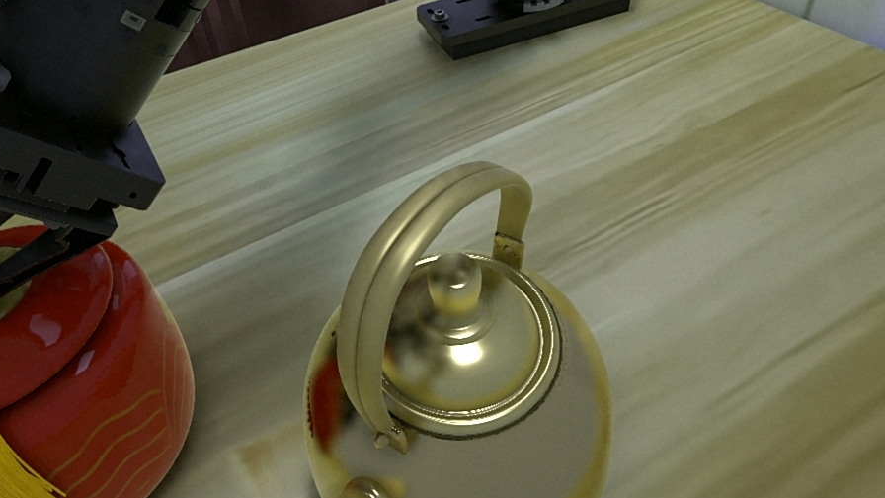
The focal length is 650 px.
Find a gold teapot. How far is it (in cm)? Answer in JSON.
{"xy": [466, 480], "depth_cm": 21.0}
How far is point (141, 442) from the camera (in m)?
0.28
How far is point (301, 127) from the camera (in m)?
0.53
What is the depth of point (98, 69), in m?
0.21
